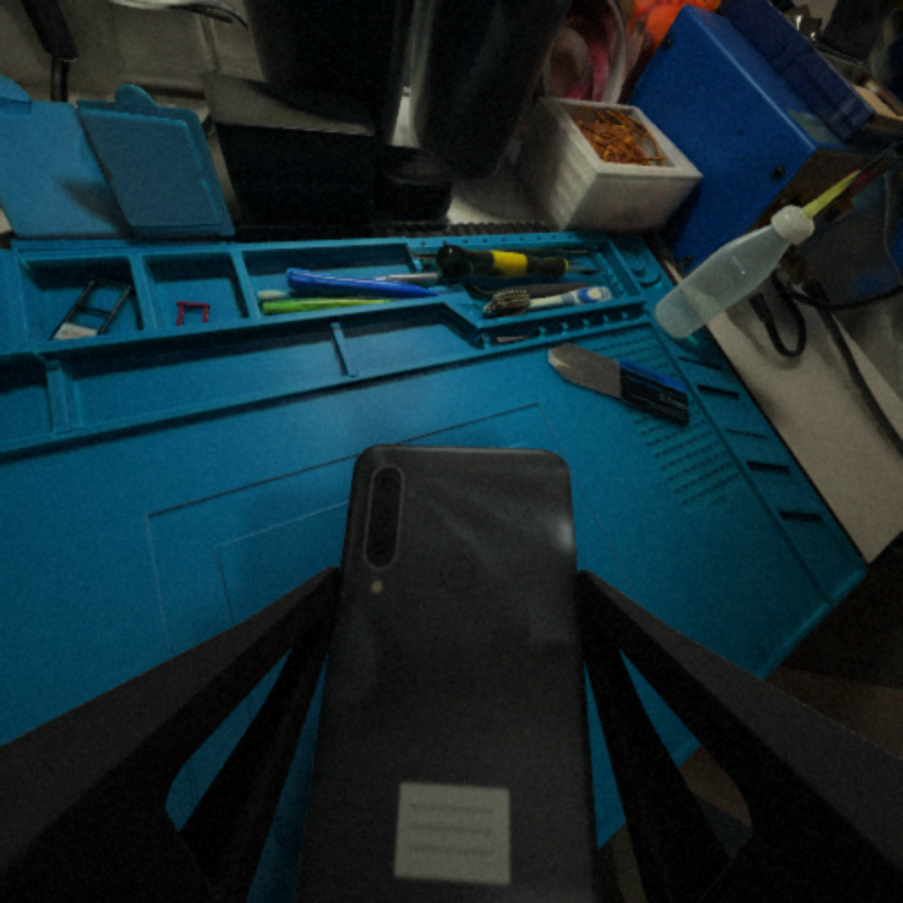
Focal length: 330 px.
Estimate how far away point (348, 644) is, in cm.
9.8
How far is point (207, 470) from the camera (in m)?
0.14
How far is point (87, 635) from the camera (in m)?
0.12
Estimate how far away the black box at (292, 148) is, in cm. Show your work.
Actual span ≈ 7.6 cm
Edges: (220, 148), (375, 148)
Span in the image = 375 - 220 = 155 px
Distance from the camera = focal length · actual span / span in the image = 330 · 7.6 / 155 = 16.2 cm
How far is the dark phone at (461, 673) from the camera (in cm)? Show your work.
Actual span ≈ 7.4 cm
Edges: (324, 673), (585, 673)
Span in the image = 585 - 324 = 261 px
Distance from the camera = focal length · actual span / span in the image = 330 · 7.4 / 261 = 9.4 cm
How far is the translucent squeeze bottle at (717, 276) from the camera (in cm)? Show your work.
Actual span ≈ 3.6 cm
Edges: (705, 261), (738, 301)
Span in the image = √((738 - 705)² + (301 - 261)²) = 52 px
Distance from the camera = focal length · actual span / span in the image = 330 · 3.6 / 52 = 22.8 cm
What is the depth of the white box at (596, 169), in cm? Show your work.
Actual span ≈ 14.9 cm
Edges: (515, 160), (700, 181)
Span in the image = √((700 - 515)² + (181 - 160)²) = 186 px
Distance from the camera = focal length · actual span / span in the image = 330 · 14.9 / 186 = 26.4 cm
